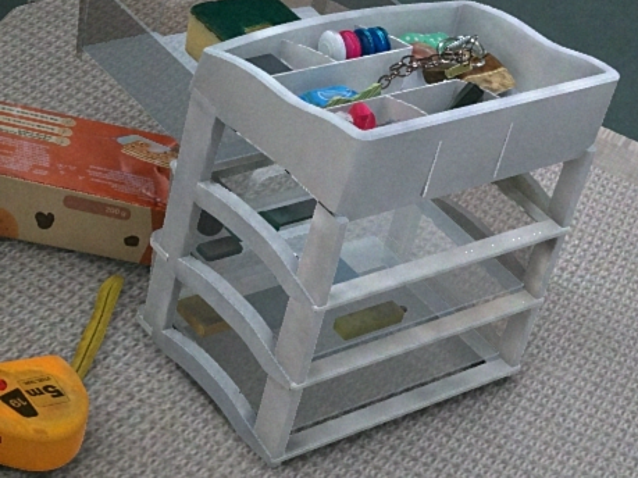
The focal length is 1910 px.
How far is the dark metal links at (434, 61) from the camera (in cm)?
118.1
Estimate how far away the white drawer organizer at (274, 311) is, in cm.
116.9
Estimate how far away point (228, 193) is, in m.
1.134
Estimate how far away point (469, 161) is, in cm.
111.1
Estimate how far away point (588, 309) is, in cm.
138.7
